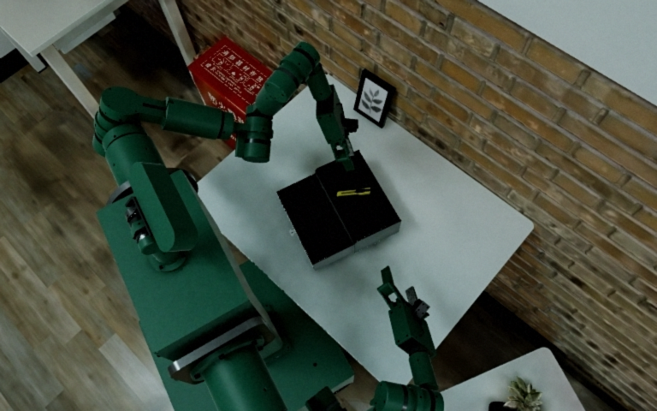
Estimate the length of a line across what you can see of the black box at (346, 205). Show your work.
Physical size ≈ 27.8 cm
Edge pixels: (290, 233), (381, 188)
Apparent size = √((381 - 290)² + (233 - 188)²) = 102 px
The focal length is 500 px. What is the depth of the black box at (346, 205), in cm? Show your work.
Distance from the camera = focal length · physical size / apparent size = 500 · 27.8 / 102 = 136.3 cm
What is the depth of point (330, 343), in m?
1.690
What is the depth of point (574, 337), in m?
1.709
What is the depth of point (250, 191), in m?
1.456
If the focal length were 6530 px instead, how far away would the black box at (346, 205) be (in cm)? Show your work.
Distance from the camera = focal length · physical size / apparent size = 6530 · 27.8 / 102 = 1779.7 cm
